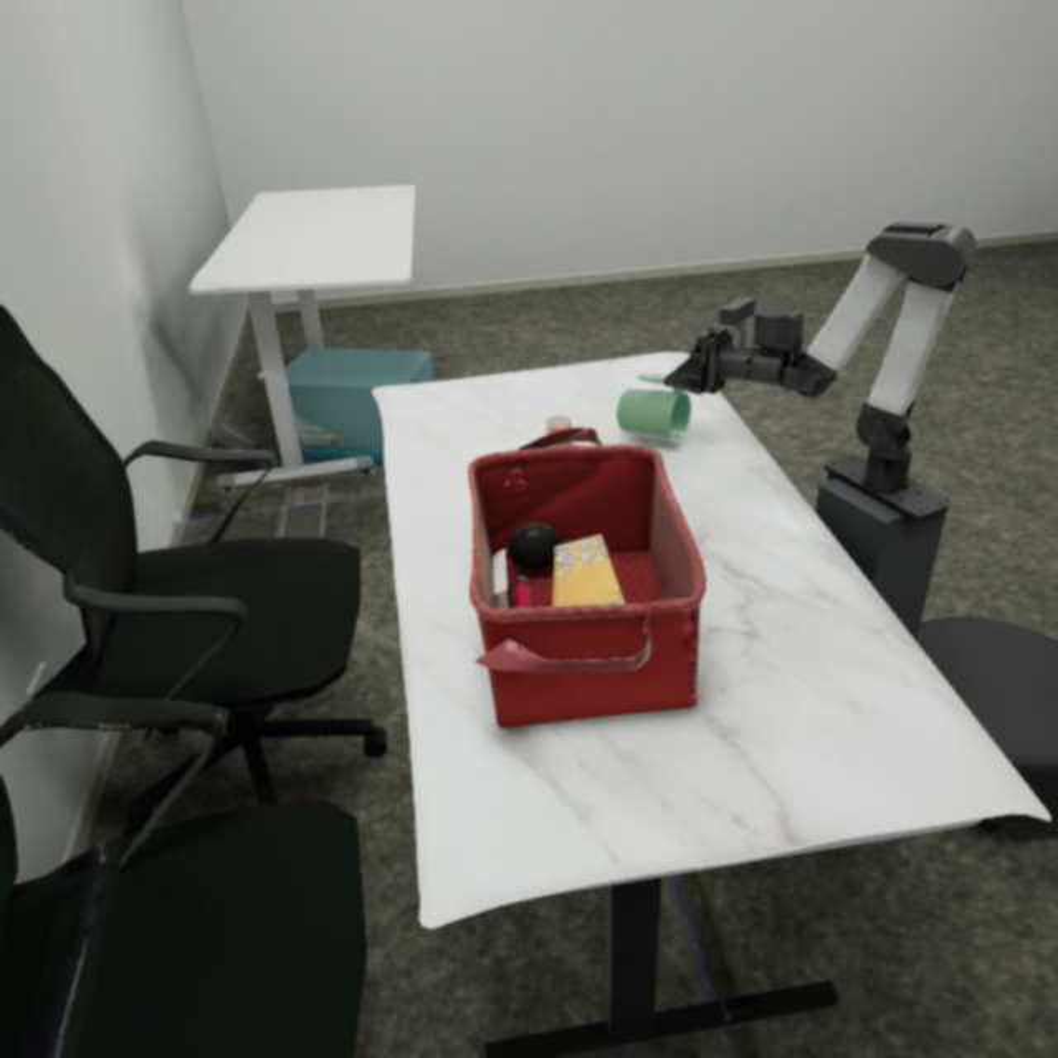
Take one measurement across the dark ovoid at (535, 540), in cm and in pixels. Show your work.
Actual size ~ 7.0 cm
Endpoints: (524, 570), (542, 524)
Size in the image = sqrt((542 - 524)**2 + (570 - 524)**2) = 49 px
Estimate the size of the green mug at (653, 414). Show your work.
Actual size ~ 13.4 cm
Endpoints: (617, 414), (690, 414)
Size in the image = 690 - 617 = 73 px
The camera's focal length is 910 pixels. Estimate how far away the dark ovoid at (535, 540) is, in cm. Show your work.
Distance from the camera = focal length * actual size / size in the image = 910 * 7.0 / 49 = 130.0 cm
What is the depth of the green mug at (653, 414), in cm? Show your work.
Distance from the camera = focal length * actual size / size in the image = 910 * 13.4 / 73 = 167.0 cm
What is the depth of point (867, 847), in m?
1.739
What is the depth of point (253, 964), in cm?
112.6
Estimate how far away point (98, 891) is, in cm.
122.7
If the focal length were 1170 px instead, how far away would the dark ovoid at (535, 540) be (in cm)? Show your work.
Distance from the camera = focal length * actual size / size in the image = 1170 * 7.0 / 49 = 167.1 cm
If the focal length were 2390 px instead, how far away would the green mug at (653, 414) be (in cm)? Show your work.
Distance from the camera = focal length * actual size / size in the image = 2390 * 13.4 / 73 = 438.7 cm
